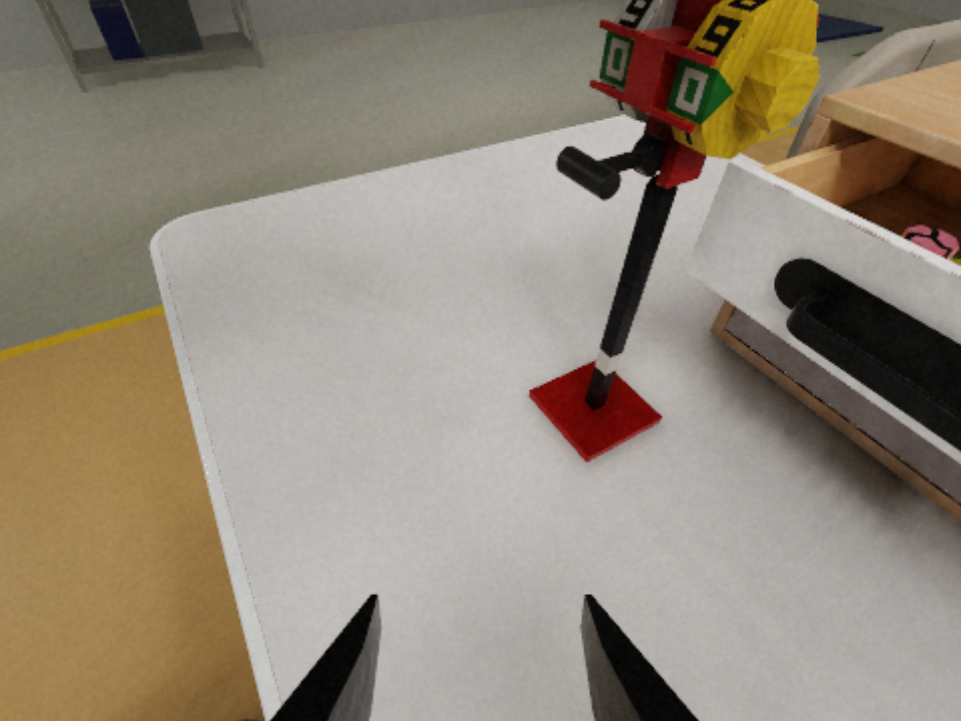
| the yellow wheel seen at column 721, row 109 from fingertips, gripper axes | 10.1 cm right, 10.9 cm up and 15.7 cm forward |
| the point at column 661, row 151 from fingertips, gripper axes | 9.0 cm right, 9.3 cm up and 19.1 cm forward |
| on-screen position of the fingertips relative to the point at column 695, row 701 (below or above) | above |
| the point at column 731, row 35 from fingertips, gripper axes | 9.6 cm right, 13.3 cm up and 14.9 cm forward |
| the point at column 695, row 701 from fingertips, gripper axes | 12.0 cm right, 18.2 cm down and 9.9 cm forward |
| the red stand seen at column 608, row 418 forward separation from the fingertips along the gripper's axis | 26.9 cm |
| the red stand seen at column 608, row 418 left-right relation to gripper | right |
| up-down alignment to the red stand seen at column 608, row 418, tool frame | 9.8 cm down |
